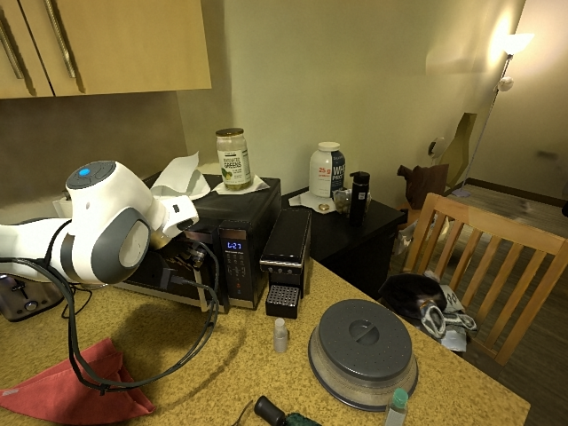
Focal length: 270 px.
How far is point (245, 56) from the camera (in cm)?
118.7
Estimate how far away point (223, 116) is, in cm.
122.0
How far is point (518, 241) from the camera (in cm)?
89.6
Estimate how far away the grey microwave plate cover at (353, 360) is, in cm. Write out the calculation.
True span ≈ 24.1 cm
Edge pixels: (317, 380), (407, 331)
Span in the image = √((407 - 317)² + (380 - 331)²) = 102 px
Distance = focal length · true span / span in the image = 270 · 24.1 / 102 = 63.8 cm
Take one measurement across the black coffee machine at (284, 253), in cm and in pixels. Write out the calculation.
True span ≈ 25.8 cm
Edge pixels: (280, 285), (292, 208)
Span in the image = √((292 - 280)² + (285 - 208)²) = 78 px
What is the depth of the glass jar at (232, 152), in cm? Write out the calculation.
True span ≈ 18.7 cm
Edge pixels: (229, 128), (238, 189)
Span in the image = √((238 - 229)² + (189 - 128)²) = 62 px
Distance = focal length · true span / span in the image = 270 · 18.7 / 62 = 81.4 cm
